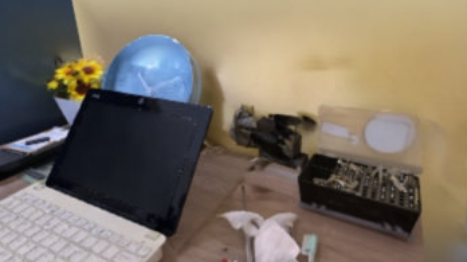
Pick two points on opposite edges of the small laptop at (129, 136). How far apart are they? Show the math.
Actual size: about 16.7 cm
Edge pixels: (104, 210), (143, 95)
Size in pixels = sqrt((143 - 104)^2 + (210 - 95)^2) = 121 px
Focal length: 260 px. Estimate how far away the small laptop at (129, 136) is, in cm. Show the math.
Distance from the camera = focal length * actual size / size in pixels = 260 * 16.7 / 121 = 35.9 cm
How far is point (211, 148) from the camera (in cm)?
56.2
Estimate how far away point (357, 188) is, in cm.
36.4
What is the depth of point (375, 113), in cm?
42.3
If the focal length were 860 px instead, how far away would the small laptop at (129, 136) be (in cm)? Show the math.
Distance from the camera = focal length * actual size / size in pixels = 860 * 16.7 / 121 = 118.7 cm
